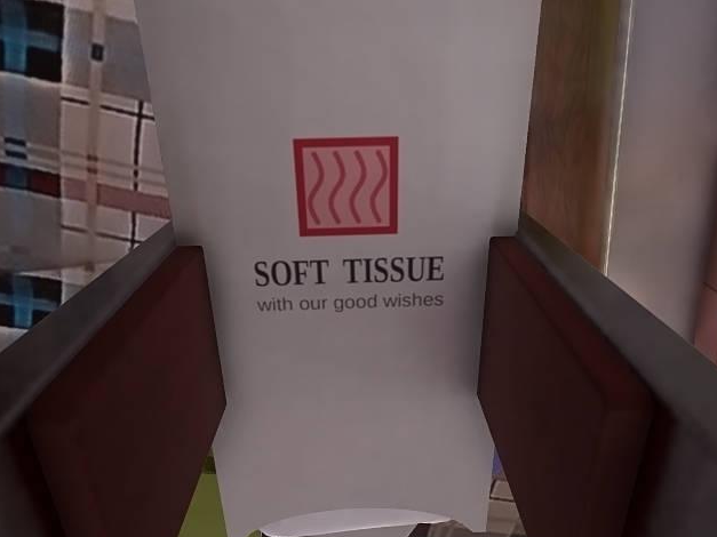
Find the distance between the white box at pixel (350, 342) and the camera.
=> About 6.6 cm from the camera.
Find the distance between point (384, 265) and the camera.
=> About 6.2 cm from the camera.
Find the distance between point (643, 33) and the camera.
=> About 14.1 cm from the camera.
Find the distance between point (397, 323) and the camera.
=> About 6.5 cm from the camera.
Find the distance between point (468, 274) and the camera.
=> About 6.3 cm from the camera.
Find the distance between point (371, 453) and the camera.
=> About 7.3 cm from the camera.
